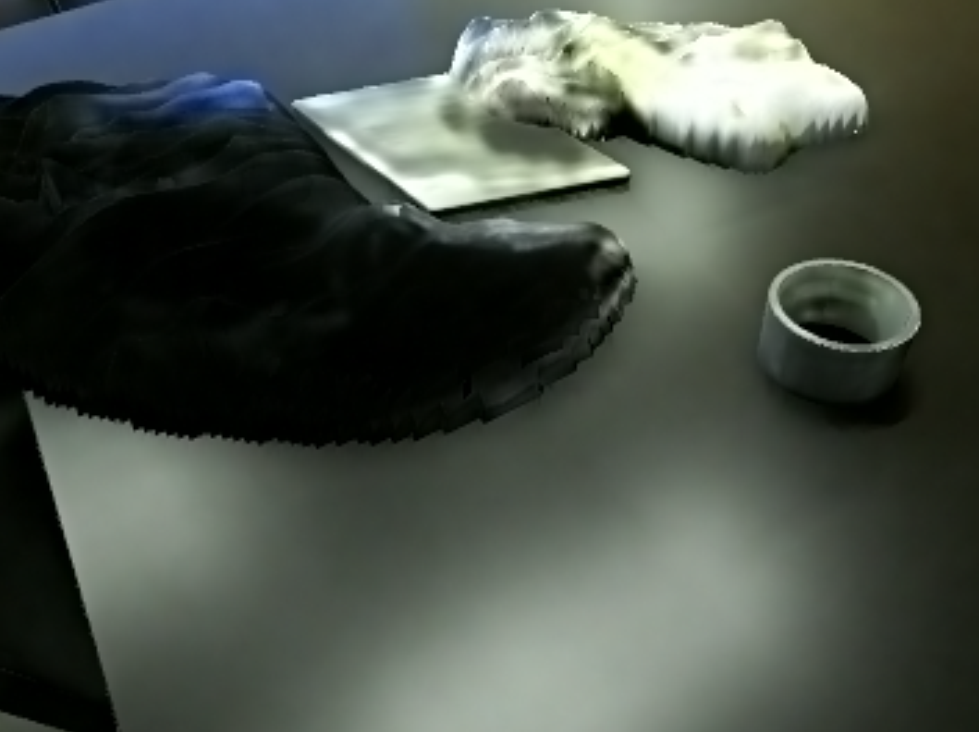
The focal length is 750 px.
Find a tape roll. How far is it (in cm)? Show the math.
Pixel: (822, 384)
Edges: (766, 309), (906, 356)
Size in the image = sqrt((906 - 766)^2 + (356 - 309)^2) = 148 px
Real size: about 8.7 cm
Depth = focal length * real size / size in the image = 750 * 8.7 / 148 = 44.1 cm
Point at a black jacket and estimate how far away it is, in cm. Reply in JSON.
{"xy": [112, 250], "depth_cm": 55.8}
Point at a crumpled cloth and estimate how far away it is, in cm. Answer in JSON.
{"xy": [741, 81], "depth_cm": 66.5}
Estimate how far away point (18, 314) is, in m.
0.545
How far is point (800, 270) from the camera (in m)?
0.496
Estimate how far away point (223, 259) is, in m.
0.548
